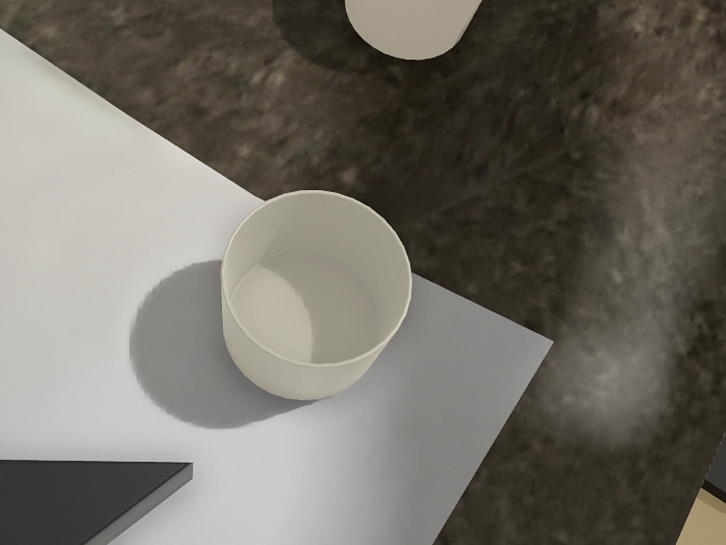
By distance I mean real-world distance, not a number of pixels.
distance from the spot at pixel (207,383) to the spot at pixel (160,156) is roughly 7.9 cm
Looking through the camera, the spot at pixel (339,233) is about 31.5 cm away.
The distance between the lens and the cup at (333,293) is 32.6 cm.
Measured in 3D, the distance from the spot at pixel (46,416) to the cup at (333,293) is 9.3 cm.
